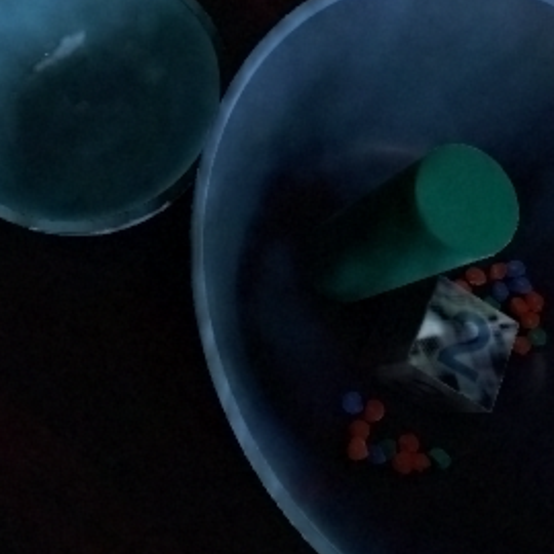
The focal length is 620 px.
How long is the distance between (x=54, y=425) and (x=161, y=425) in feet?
0.101

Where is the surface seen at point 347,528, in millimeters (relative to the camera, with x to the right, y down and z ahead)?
(15, 58, 152)

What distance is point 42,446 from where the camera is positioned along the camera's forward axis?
17.2 cm

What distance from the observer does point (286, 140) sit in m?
0.194

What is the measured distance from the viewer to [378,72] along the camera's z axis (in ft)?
0.650

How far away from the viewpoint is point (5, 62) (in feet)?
0.568

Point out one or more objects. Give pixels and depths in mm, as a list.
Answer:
- number block (440,331): 187 mm
- teal measuring cup (85,62): 186 mm

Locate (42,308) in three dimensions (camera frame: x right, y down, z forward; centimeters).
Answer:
(-7.1, 0.9, 17.9)

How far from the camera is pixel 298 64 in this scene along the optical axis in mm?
168

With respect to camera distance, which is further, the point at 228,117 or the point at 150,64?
the point at 150,64

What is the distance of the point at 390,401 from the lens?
0.212 m

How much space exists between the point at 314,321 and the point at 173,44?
0.324 ft

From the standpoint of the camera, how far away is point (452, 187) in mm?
152

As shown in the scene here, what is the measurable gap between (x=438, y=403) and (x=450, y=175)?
8.0 cm

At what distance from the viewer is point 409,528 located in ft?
0.580

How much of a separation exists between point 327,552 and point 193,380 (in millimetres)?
77
